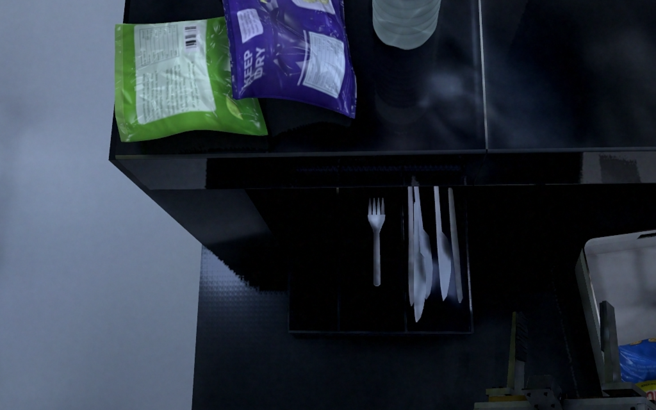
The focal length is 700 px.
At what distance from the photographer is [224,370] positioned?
0.997 meters

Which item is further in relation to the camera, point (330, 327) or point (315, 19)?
point (330, 327)

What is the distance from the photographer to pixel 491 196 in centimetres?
103.8

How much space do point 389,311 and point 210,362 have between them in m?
0.266

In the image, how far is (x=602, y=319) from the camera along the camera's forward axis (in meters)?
0.662

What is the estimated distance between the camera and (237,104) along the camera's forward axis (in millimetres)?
610

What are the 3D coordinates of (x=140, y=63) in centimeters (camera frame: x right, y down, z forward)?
(-16.7, -12.6, 62.6)

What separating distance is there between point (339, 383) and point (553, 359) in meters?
0.296

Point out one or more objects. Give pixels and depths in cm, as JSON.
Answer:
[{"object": "knife", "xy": [411, 270], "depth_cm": 100.7}, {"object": "black utensil rack", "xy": [341, 252], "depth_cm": 102.5}, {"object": "green snack bag", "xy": [156, 57], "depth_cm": 62.1}, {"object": "fork", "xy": [377, 225], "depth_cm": 103.0}]

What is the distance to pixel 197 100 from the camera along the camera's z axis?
23.96 inches

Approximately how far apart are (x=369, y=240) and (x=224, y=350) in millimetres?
261

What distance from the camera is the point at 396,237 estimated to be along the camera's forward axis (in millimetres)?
1025

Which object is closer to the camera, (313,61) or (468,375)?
(313,61)

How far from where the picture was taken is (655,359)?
0.870 m

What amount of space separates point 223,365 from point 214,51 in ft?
1.743

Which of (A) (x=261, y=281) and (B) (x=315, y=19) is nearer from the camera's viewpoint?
(B) (x=315, y=19)

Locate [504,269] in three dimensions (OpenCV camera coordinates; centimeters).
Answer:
(25.3, 9.2, 100.7)

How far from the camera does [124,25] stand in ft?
2.114
